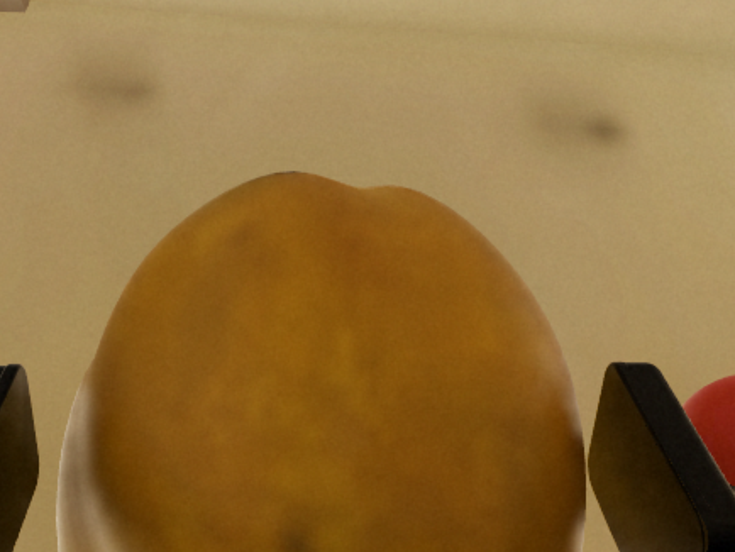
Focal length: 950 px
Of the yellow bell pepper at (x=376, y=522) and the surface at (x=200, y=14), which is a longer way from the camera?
surface at (x=200, y=14)

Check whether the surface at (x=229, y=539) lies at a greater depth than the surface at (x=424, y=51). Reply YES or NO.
NO

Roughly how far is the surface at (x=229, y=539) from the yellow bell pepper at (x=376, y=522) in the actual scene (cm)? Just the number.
1.7

